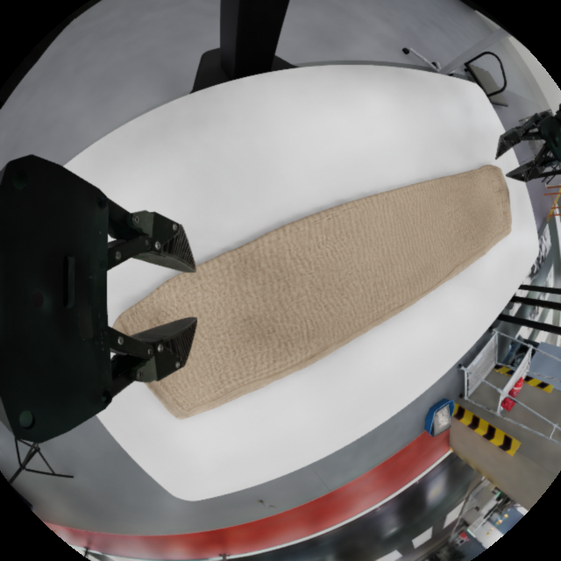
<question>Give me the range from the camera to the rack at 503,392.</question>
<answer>95.6cm.</answer>
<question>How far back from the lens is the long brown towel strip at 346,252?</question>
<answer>27.6cm.</answer>
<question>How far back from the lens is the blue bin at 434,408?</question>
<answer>135.9cm.</answer>
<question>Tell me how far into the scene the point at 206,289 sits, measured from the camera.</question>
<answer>24.9cm.</answer>
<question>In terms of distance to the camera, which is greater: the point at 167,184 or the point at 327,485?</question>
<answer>The point at 327,485.</answer>
